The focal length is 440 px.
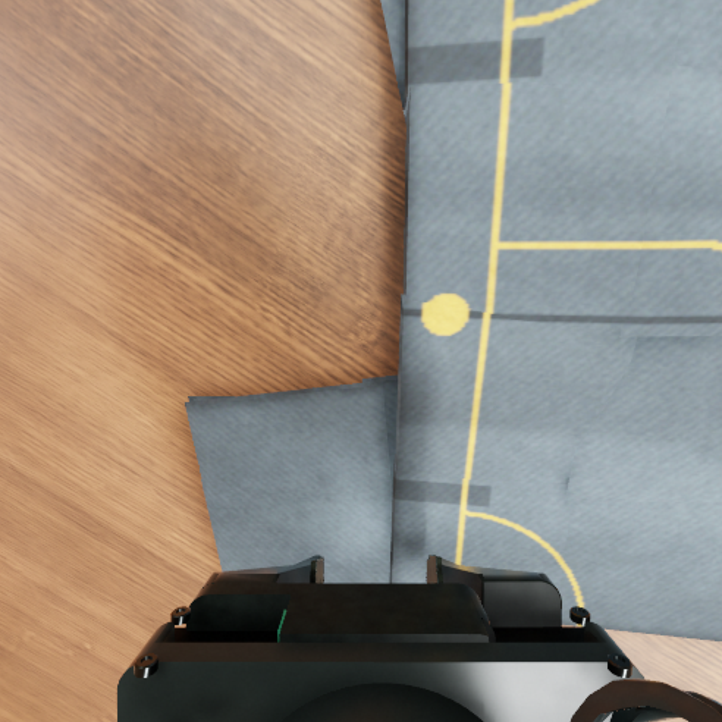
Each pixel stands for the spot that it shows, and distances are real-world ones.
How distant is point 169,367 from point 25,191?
0.092 meters

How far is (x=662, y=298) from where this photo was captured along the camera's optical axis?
0.467ft

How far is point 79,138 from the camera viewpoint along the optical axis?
0.576ft

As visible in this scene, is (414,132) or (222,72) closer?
(414,132)

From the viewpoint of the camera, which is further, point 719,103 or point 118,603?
point 118,603

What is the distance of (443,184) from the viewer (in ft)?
0.468

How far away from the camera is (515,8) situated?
127 mm

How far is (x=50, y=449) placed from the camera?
22.2 cm

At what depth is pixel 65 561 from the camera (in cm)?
24.3

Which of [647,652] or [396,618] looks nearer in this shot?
[396,618]

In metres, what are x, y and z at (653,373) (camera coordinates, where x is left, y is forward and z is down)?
(-0.104, 0.155, 0.005)

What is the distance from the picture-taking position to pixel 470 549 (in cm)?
19.0

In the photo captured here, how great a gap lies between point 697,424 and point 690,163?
0.297ft

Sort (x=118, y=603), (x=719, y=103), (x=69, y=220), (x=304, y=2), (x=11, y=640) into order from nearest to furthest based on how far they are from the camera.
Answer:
(x=719, y=103)
(x=304, y=2)
(x=69, y=220)
(x=118, y=603)
(x=11, y=640)

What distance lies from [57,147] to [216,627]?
7.35 inches

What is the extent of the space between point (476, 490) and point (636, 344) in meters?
0.082

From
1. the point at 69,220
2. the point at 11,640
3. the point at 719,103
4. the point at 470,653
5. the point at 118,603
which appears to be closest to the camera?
the point at 470,653

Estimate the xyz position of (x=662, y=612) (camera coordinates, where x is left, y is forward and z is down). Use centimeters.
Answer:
(-12.9, 18.5, 10.8)

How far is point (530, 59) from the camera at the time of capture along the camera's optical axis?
13.0 centimetres

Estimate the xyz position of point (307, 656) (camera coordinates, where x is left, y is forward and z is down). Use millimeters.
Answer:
(10, 85, 58)

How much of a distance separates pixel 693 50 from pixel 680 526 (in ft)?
0.539

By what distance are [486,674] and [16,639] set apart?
31.7 cm

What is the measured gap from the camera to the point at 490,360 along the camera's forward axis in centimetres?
15.9
